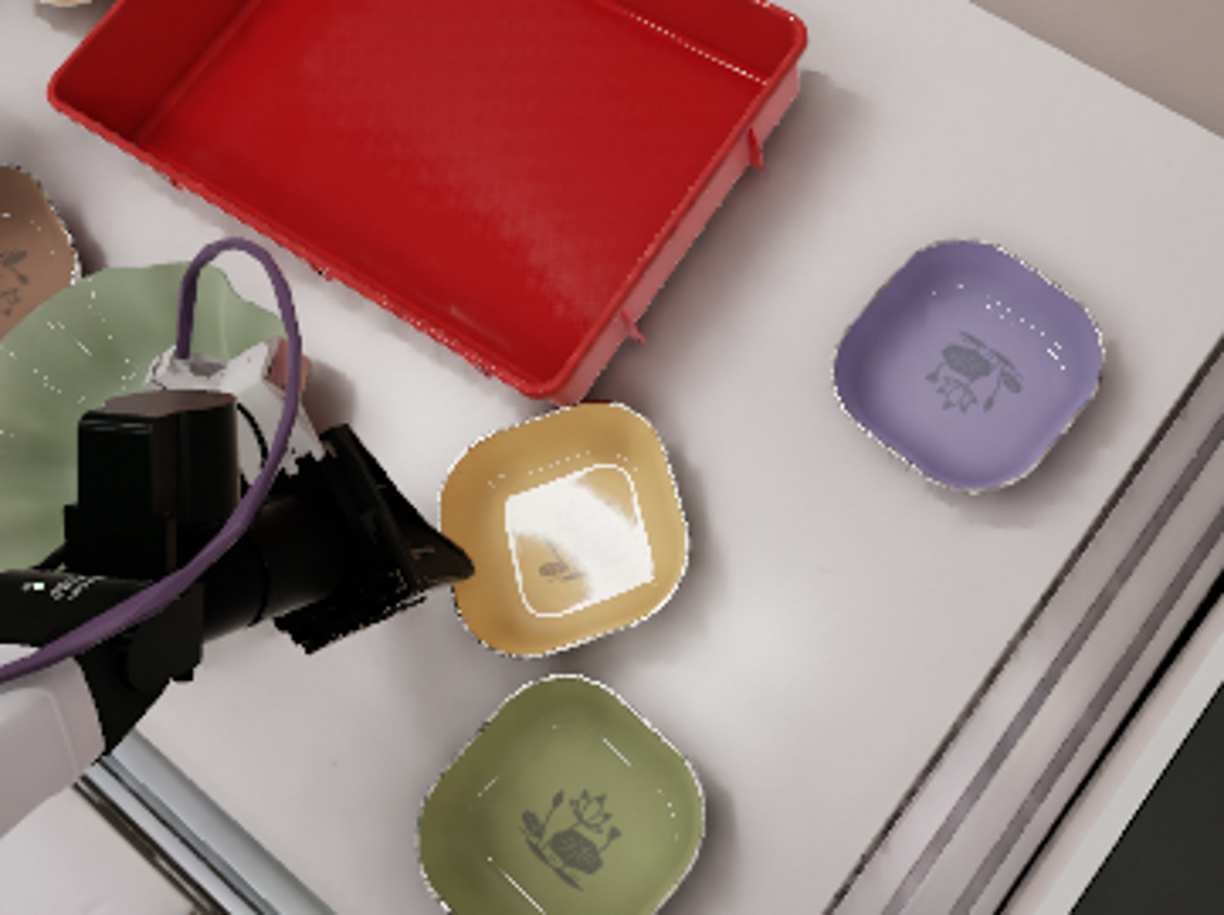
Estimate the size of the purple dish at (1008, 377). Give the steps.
Real size: about 14.2 cm
Opposite edges: (878, 291), (1060, 436)
Size in the image = sqrt((1060 - 878)^2 + (436 - 291)^2) = 233 px
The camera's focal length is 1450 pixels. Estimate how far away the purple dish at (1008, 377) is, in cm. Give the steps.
Distance = focal length * real size / size in the image = 1450 * 14.2 / 233 = 88.4 cm
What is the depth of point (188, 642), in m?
0.634
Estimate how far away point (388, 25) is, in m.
1.041
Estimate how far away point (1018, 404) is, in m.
0.881
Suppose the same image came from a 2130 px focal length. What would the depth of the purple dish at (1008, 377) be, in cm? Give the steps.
Distance = focal length * real size / size in the image = 2130 * 14.2 / 233 = 129.8 cm
